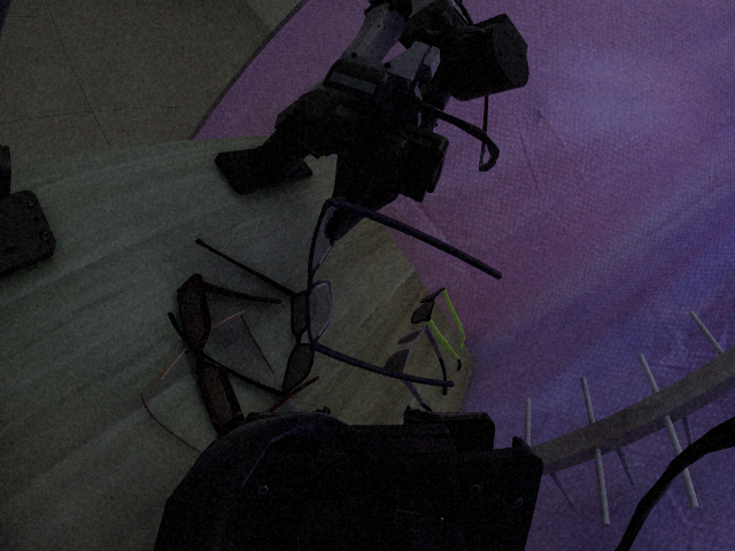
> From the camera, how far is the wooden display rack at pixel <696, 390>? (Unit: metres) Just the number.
0.199
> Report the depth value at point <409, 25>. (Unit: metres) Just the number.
0.322
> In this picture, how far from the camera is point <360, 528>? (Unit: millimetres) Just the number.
62
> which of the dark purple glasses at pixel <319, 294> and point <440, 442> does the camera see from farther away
dark purple glasses at pixel <319, 294>
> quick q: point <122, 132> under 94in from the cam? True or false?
True.
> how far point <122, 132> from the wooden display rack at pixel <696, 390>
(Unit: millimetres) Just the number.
1774
